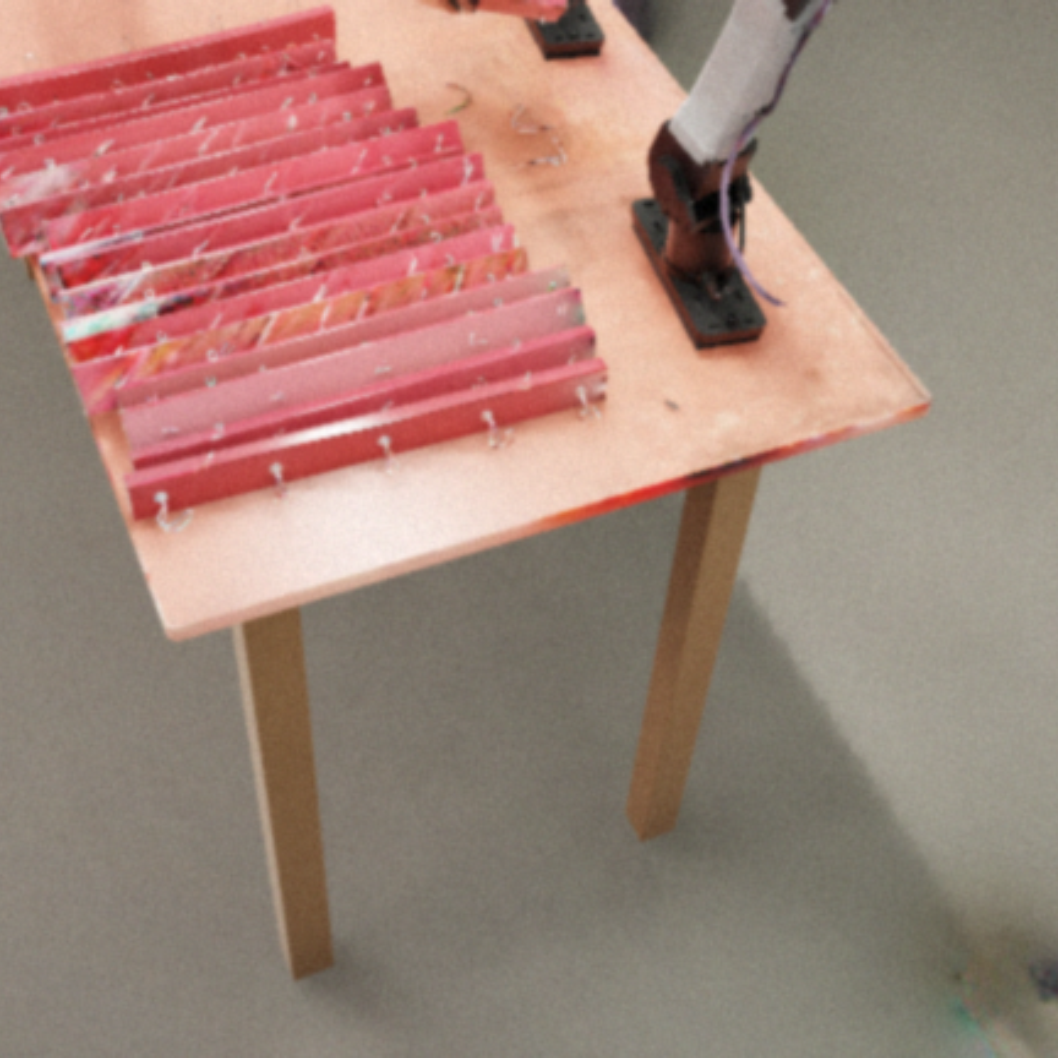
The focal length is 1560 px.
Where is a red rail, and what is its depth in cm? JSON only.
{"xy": [493, 402], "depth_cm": 131.4}
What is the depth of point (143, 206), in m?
1.400
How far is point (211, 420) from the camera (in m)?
1.259
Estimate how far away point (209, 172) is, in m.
1.453
